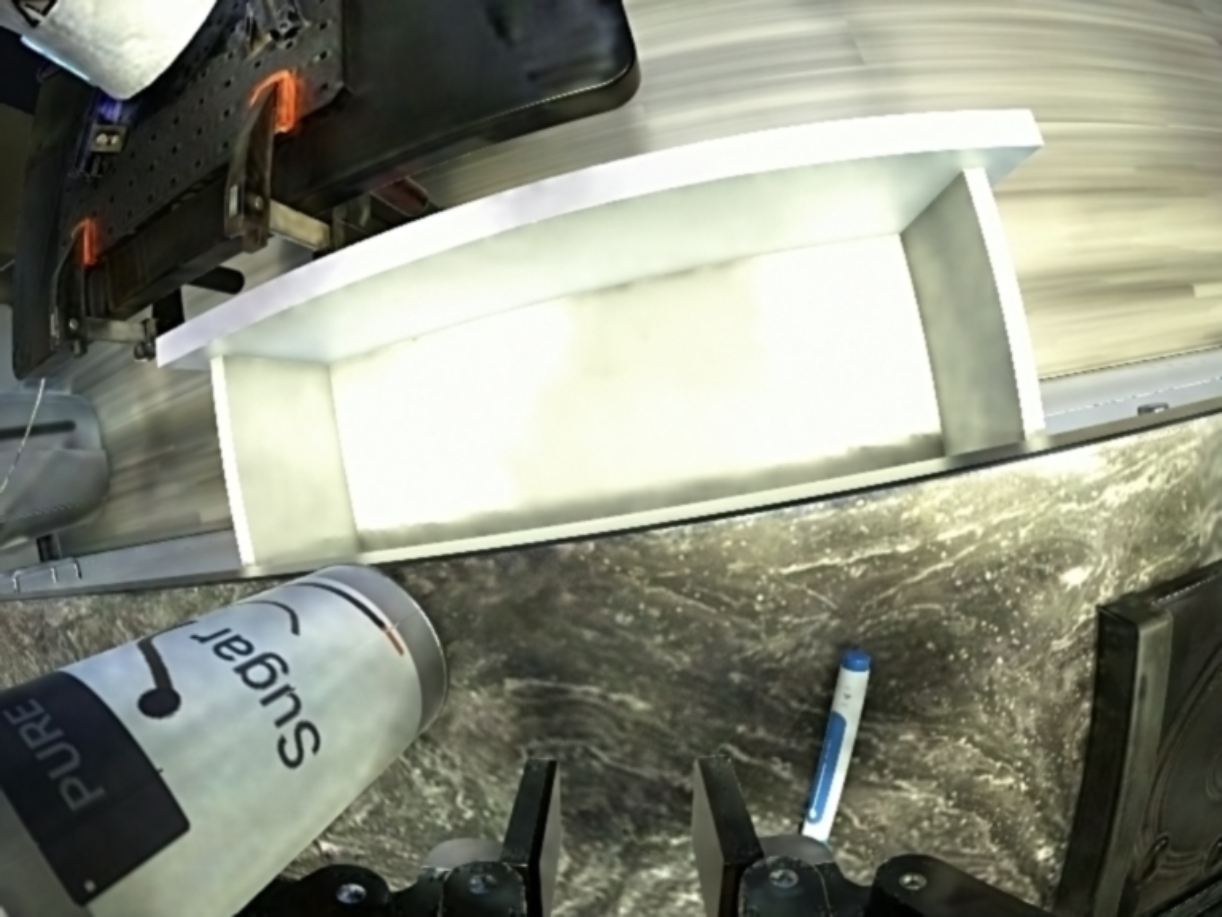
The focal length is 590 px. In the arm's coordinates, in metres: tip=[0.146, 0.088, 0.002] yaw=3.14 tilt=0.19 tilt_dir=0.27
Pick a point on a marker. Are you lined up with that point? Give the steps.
Marker: pixel (818, 822)
Where the gripper would land: (664, 653)
Offset right in the picture ≈ 0.059 m
Offset up in the picture ≈ -0.063 m
Picture right, in the arm's axes = (cos(yaw), sin(yaw)) = (cos(3.14), sin(3.14)) = (-1.000, 0.002)
Picture up, in the arm's axes = (-sin(yaw), cos(yaw)) = (-0.002, -1.000)
Move = offset right · picture right + offset up · picture up = 0.059 · (-1.000, 0.002) + (-0.063) · (-0.002, -1.000) = (-0.059, 0.063) m
Target = tip + move = (0.146, 0.088) + (-0.059, 0.063) = (0.087, 0.151) m
Distance to move = √((-0.059)² + 0.063²) = 0.086 m
Lined up (within 0.02 m)? 0.086 ≥ 0.02, so no
